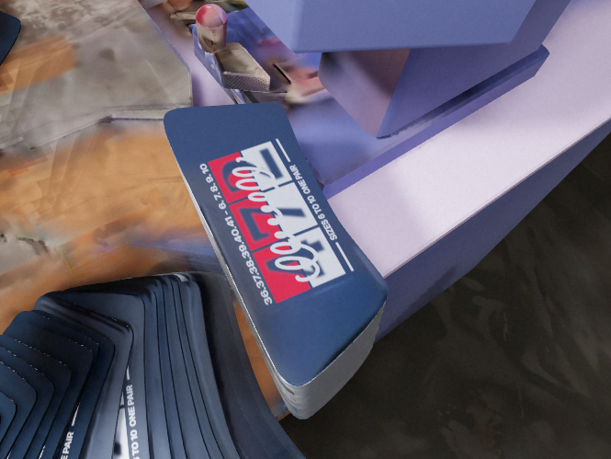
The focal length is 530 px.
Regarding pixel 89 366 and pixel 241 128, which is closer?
pixel 89 366

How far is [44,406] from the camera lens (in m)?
0.36

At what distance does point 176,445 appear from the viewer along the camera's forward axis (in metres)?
0.35

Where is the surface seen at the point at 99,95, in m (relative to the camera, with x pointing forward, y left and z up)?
(0.528, 0.206, 0.134)

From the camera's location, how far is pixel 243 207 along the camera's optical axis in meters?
0.37

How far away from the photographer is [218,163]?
38.5 cm

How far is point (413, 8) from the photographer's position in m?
0.33

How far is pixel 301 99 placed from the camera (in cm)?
57.7

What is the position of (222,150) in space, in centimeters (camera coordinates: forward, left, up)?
(39.1, 6.1, 5.8)

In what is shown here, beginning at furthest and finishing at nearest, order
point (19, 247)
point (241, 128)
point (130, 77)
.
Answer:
point (130, 77), point (19, 247), point (241, 128)

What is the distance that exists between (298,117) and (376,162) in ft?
0.32

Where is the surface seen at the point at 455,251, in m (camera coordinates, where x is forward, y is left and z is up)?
(0.868, -0.243, -0.036)

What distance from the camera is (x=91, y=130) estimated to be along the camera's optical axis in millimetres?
508

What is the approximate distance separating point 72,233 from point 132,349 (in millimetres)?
140

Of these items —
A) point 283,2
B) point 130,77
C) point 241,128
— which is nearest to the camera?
point 283,2

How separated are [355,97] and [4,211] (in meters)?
0.34

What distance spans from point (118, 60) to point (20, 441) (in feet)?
1.23

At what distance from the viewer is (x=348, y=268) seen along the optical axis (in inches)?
13.85

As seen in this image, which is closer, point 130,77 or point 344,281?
point 344,281

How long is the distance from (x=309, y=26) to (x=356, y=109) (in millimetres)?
234

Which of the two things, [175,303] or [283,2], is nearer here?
[283,2]

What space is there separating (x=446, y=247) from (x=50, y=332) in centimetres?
53.5

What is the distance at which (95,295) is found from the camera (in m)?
0.40
